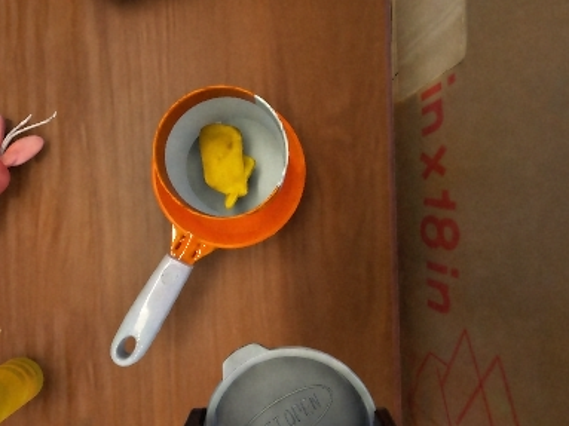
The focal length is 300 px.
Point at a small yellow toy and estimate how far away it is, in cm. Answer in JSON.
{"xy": [220, 137], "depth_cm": 18.1}
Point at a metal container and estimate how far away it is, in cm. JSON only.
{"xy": [271, 402], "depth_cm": 12.1}
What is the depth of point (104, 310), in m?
0.204
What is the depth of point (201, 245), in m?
0.177
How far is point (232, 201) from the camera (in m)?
0.176
